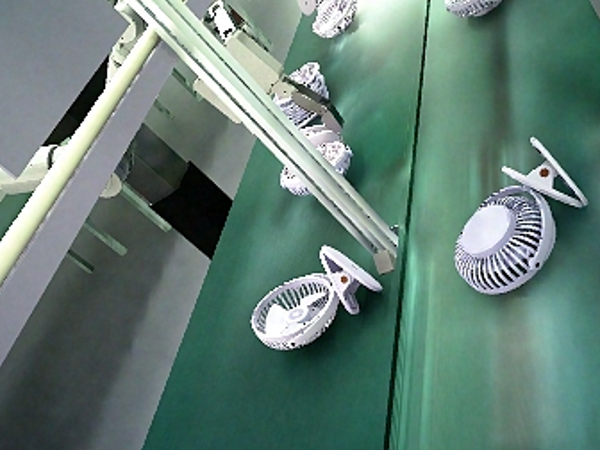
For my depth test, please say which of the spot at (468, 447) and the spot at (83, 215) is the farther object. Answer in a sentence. The spot at (468, 447) is farther.
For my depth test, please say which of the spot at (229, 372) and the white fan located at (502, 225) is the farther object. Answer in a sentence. The spot at (229, 372) is farther.
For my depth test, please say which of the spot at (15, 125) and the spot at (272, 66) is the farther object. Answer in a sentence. The spot at (272, 66) is farther.
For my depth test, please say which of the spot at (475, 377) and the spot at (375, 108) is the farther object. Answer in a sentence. The spot at (375, 108) is farther.
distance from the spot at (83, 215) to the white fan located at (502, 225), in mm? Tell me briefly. 510 mm or so.
